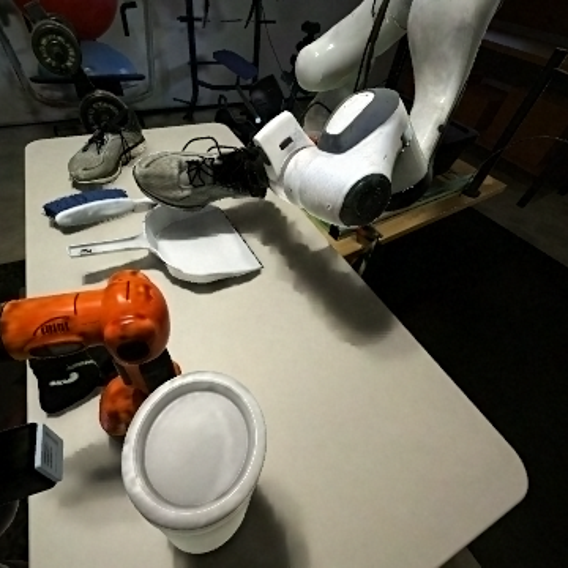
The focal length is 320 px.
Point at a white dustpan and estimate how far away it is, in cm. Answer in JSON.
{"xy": [204, 254], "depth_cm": 66.6}
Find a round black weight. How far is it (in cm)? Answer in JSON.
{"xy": [62, 49], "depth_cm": 96.7}
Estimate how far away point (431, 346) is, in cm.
161.0
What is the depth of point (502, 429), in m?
1.35
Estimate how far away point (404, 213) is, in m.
1.07
